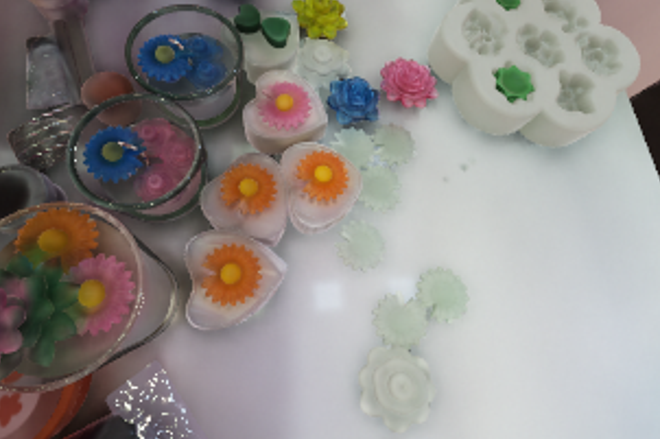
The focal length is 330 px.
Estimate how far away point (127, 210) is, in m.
0.14
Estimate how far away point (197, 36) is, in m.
0.18
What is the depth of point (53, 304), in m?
0.10
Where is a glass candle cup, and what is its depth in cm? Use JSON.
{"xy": [49, 315], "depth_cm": 9.4}
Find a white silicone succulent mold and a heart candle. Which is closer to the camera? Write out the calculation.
White silicone succulent mold: pixel (580, 79), depth ≈ 19.7 cm
Heart candle: pixel (239, 267), depth ≈ 14.8 cm
Compare the depths: 14.8 < 19.7
Closer: heart candle
